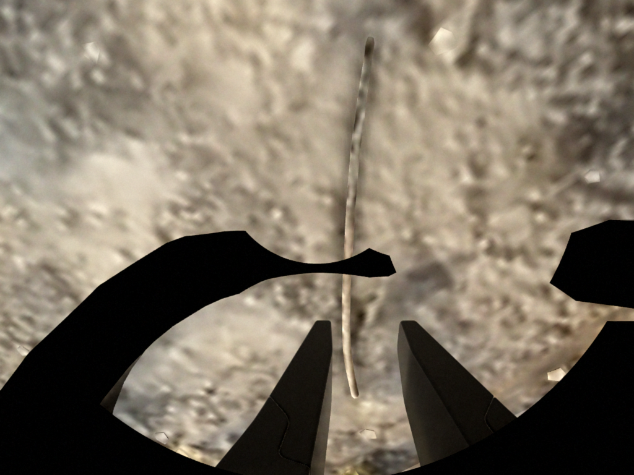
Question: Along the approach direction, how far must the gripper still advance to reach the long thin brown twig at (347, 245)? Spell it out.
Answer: forty-five millimetres

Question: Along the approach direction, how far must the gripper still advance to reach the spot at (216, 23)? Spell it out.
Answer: forty-nine millimetres

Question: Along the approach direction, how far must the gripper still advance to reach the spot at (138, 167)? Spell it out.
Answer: forty-nine millimetres

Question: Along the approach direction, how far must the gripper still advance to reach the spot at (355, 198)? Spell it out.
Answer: forty-six millimetres

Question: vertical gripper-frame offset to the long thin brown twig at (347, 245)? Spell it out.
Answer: up three millimetres

